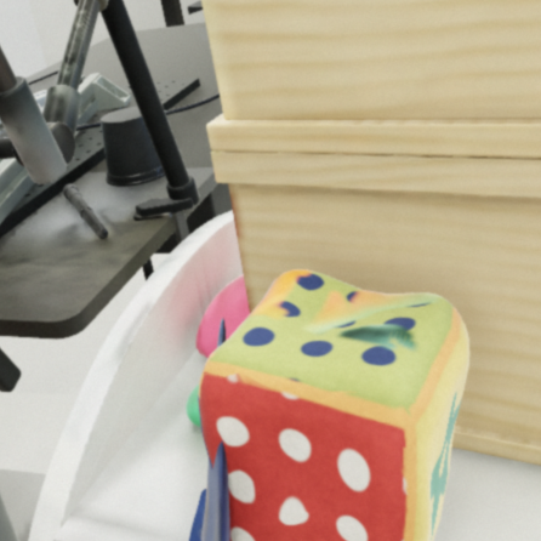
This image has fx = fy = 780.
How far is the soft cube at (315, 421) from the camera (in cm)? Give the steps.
Real size ≈ 5.9 cm
Endpoints: (200, 415), (453, 430)
Size in pixels = √((453 - 200)² + (430 - 415)²) = 253 px
Depth = focal length × real size / size in pixels = 780 × 5.9 / 253 = 18.2 cm
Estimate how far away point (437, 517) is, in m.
0.20
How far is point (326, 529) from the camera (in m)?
0.18
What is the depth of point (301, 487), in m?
0.18
